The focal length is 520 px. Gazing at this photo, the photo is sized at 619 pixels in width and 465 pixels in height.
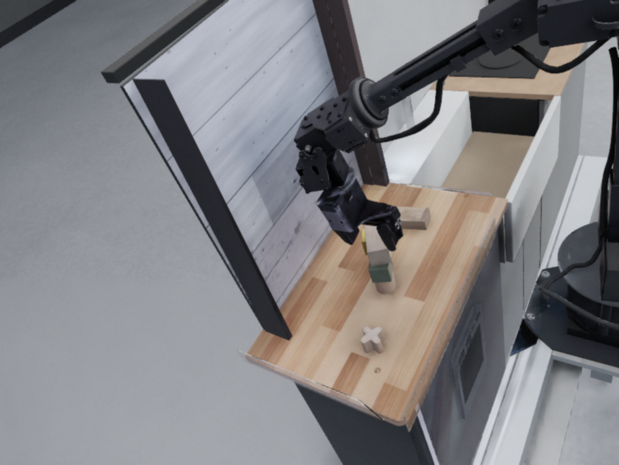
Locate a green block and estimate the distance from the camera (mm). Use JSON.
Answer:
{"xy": [381, 277], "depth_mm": 691}

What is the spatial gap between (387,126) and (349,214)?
428 millimetres

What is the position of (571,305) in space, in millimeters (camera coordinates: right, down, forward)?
(253, 70, 498)

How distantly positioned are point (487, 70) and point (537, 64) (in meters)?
0.708

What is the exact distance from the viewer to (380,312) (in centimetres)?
70.1

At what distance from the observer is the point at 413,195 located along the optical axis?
2.779 ft

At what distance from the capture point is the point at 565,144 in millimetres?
1217

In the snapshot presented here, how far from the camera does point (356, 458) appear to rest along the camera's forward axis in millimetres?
962

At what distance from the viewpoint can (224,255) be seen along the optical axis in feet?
2.073

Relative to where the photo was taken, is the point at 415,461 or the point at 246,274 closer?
the point at 246,274

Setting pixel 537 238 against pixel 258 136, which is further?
pixel 537 238

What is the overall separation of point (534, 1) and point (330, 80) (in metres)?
0.426

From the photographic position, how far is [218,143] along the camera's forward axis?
59.0cm

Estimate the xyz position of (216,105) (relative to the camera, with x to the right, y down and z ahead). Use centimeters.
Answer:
(-10.4, -14.2, 57.7)

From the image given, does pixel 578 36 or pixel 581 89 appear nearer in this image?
pixel 578 36

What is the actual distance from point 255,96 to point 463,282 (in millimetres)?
366

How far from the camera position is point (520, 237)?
87.4cm

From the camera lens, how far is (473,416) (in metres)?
0.943
